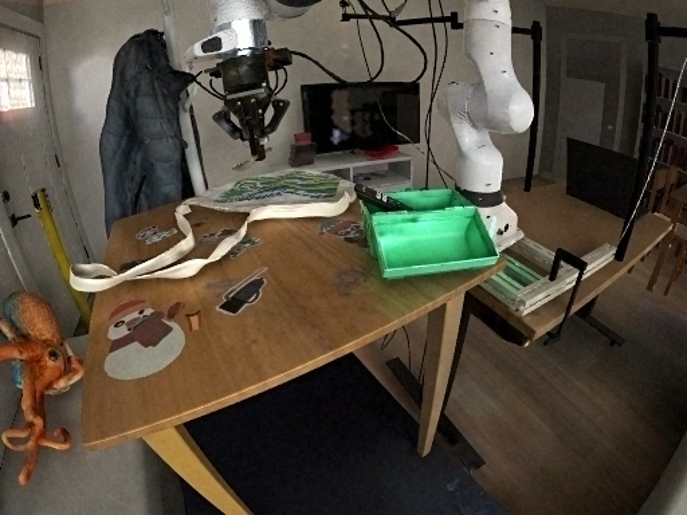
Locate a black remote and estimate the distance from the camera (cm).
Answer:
(372, 199), 40.9 cm

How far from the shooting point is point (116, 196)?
739 millimetres

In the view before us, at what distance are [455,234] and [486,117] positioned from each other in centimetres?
35.9

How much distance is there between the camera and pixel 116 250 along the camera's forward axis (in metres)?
0.492

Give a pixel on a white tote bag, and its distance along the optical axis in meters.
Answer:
(285, 203), 0.578 meters

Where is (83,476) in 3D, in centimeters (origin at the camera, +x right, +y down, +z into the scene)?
(-67.8, 57.3, 53.7)

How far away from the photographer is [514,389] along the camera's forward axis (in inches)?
49.06

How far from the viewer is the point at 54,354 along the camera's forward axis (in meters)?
0.747

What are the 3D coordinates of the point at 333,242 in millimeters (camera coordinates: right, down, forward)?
(-14, -22, 461)

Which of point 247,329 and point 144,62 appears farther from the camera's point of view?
point 144,62

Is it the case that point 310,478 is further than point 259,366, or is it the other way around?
point 310,478

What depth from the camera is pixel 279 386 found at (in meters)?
0.873

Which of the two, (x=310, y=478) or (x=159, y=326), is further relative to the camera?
(x=310, y=478)

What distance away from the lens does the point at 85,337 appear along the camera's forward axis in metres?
1.033

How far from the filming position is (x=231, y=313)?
33.2 centimetres

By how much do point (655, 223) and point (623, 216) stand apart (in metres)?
0.211

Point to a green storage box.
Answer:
[430,228]

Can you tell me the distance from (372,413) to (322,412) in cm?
12.8

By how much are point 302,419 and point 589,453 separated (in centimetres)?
113.9

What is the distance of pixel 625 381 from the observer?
44.46 inches
